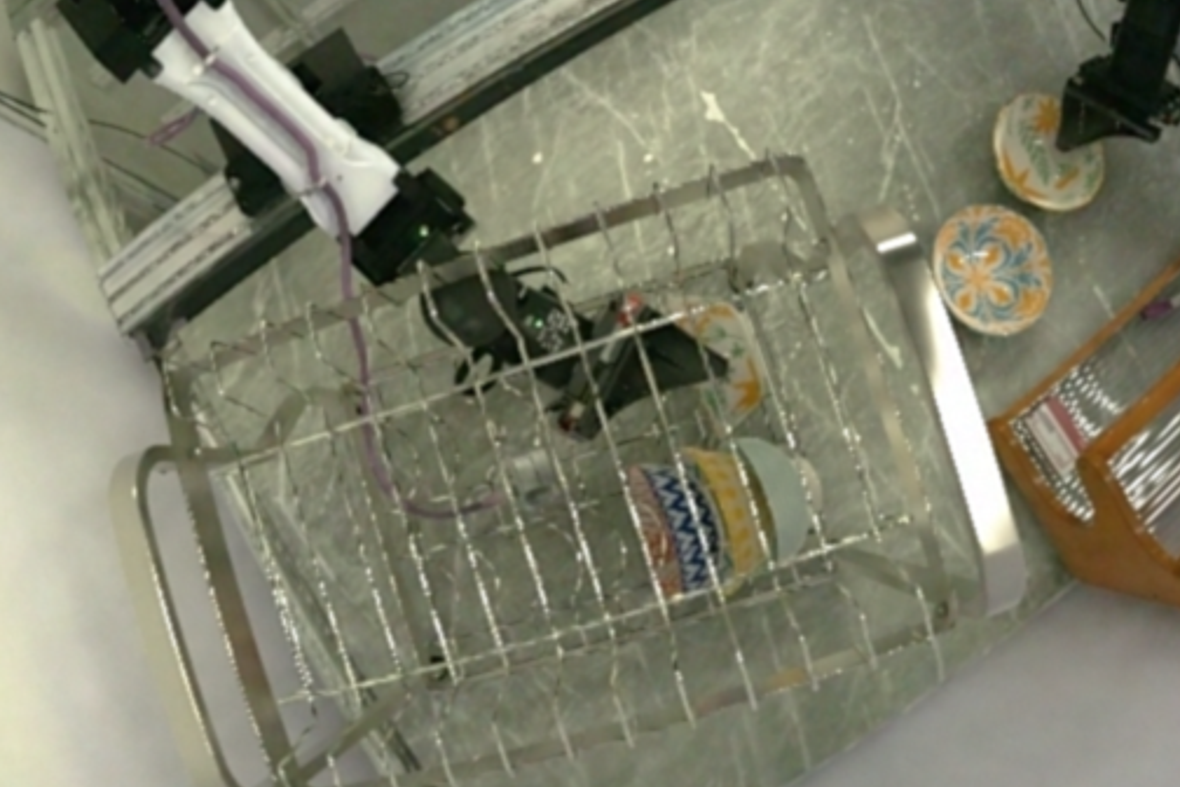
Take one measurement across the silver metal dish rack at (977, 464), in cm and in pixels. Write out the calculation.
True size ≈ 25.5 cm
Edges: (472, 253), (633, 747)
Size in the image = √((633 − 472)² + (747 − 253)²) = 520 px
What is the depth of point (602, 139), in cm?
78.9
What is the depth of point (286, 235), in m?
0.82
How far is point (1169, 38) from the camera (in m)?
0.56
